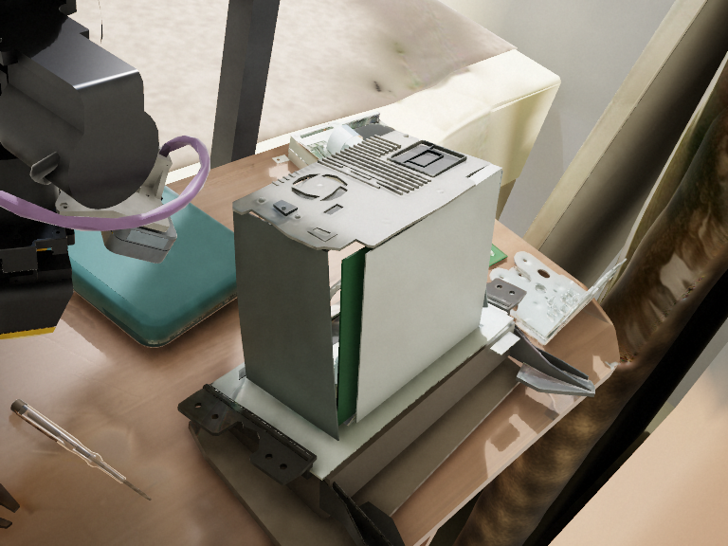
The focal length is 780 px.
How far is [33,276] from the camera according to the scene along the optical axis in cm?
47.2

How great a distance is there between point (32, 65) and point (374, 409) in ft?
1.114

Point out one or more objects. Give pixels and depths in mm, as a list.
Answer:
- clear screwdriver (64, 436): 561 mm

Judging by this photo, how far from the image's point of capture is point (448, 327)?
63.3 centimetres

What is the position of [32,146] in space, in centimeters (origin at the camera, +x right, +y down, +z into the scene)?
(-16.2, -6.2, 38.2)

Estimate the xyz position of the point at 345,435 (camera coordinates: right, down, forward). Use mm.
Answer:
(-13, 117, 565)

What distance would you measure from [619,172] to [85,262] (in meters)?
0.646

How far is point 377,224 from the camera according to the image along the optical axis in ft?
1.687

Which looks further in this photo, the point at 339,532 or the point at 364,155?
the point at 364,155

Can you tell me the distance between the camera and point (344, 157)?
594mm

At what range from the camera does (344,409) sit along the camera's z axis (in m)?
0.566

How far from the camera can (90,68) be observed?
0.372m

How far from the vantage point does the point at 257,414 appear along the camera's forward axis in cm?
57.8

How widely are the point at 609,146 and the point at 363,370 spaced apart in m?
0.429

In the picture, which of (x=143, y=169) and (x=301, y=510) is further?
(x=301, y=510)

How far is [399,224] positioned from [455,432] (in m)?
0.216

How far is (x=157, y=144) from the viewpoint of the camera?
0.413 metres

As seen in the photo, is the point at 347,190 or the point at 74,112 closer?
the point at 74,112
